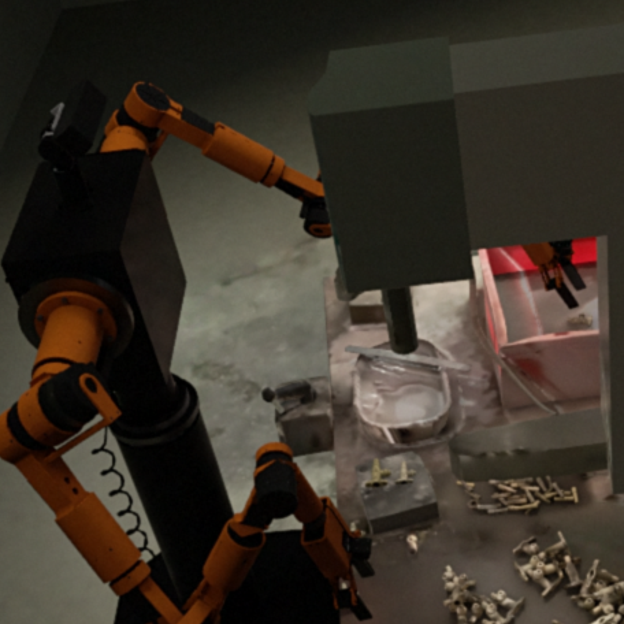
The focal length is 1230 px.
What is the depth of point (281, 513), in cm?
162.2
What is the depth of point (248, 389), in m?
3.75
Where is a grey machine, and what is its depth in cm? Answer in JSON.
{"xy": [408, 196], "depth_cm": 174.1}
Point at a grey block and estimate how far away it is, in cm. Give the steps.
Position in the image: (397, 508)
Opposite edges: (362, 500), (430, 482)
Apparent size = √((430 − 362)² + (500 − 482)²) = 70 px
Actual size ≈ 12.6 cm
Distance from the camera = focal length × actual size / apparent size = 1230 × 12.6 / 70 = 221.4 cm
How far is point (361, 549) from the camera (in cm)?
179.5
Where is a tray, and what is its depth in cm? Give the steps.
Position in the image: (409, 408)
Opposite edges: (353, 393), (450, 411)
Apparent size = √((450 − 353)² + (411 − 393)²) = 99 px
Actual size ≈ 19.3 cm
Distance from the camera = focal length × actual size / apparent size = 1230 × 19.3 / 99 = 239.8 cm
